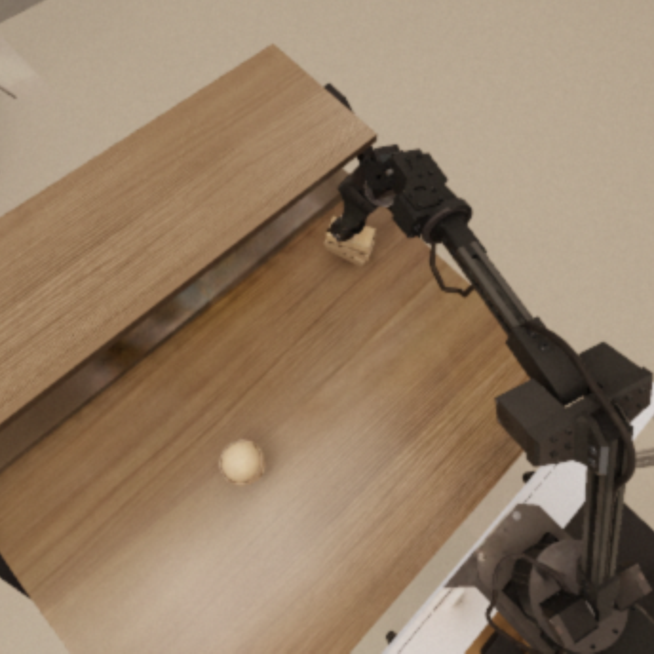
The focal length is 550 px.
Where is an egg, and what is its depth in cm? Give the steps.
Pixel: (248, 459)
Endpoints: (241, 441), (241, 482)
Size in pixels = 482 − 441 = 41 px
Real size ≈ 4.3 cm
Depth = focal length × real size ÷ size in pixels = 550 × 4.3 ÷ 41 = 57.7 cm
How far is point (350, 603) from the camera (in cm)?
60.5
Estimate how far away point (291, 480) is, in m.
0.650
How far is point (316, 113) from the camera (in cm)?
69.5
